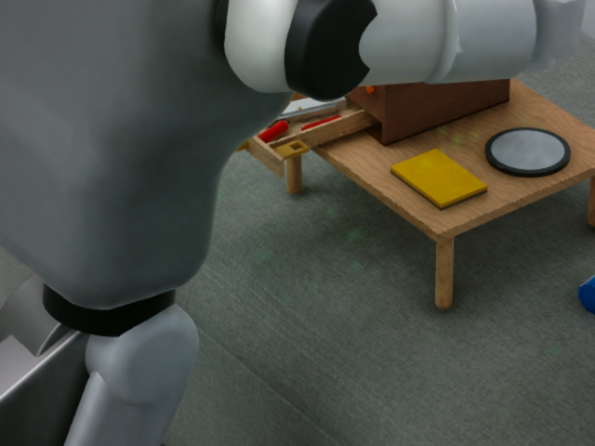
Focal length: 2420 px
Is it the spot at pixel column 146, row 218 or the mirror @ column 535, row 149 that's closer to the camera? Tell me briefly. The spot at pixel column 146, row 218 is in front.
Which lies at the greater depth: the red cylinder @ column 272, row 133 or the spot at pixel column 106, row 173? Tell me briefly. Looks like the red cylinder @ column 272, row 133.
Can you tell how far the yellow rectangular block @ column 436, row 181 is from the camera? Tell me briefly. Close to 6.5 ft.
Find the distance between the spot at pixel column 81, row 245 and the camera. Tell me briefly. The spot at pixel column 81, row 245 sits about 5.7 ft away.
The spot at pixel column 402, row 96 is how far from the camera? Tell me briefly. About 6.6 ft.
